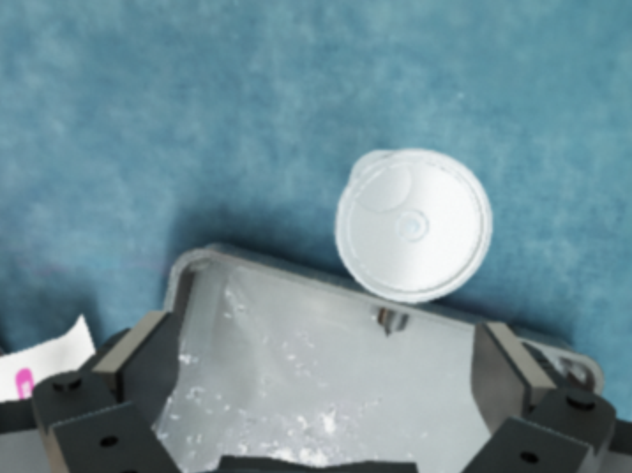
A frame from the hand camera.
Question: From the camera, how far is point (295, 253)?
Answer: 35 cm or so.

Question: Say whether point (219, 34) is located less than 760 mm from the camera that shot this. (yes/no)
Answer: yes

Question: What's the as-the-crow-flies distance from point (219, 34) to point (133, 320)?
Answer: roughly 20 cm

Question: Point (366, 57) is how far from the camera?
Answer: I'd say 32 cm.

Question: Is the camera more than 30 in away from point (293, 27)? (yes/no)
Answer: no

